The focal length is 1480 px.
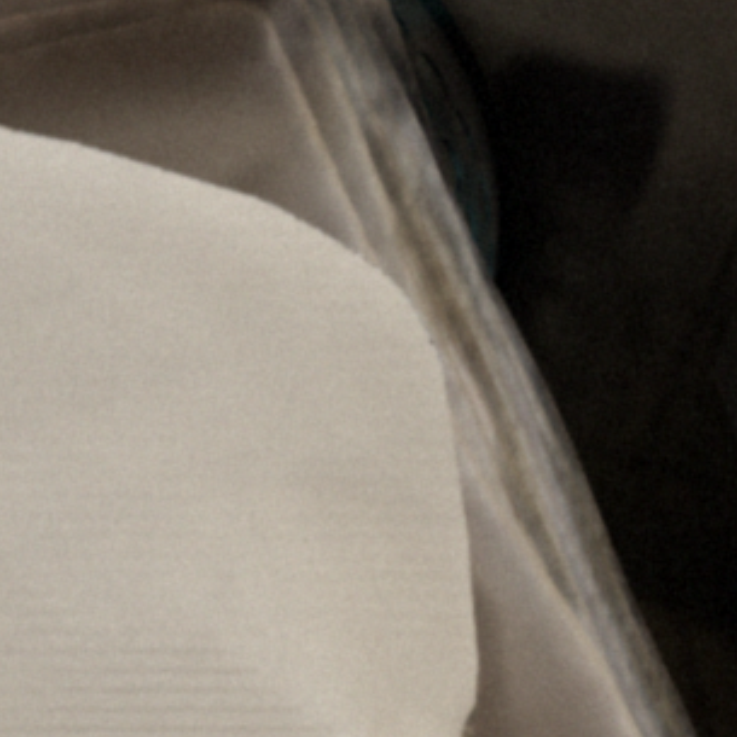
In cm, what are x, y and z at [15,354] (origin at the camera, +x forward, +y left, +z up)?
(11.3, 2.7, 0.1)

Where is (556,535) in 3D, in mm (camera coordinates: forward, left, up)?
(327, -42, -37)

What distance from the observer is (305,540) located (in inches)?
4.23

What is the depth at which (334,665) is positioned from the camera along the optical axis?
104mm

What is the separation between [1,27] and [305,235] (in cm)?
17.4

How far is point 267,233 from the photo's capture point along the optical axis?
11.0 cm

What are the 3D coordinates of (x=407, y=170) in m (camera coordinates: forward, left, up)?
(0.294, -0.008, 0.039)

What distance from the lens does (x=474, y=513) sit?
307 millimetres

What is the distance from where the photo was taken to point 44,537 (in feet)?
0.379

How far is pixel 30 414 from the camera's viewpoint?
11.4 cm

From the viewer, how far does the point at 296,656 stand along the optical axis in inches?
4.14

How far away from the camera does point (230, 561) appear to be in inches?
4.28

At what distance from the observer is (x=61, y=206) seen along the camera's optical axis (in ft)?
0.364
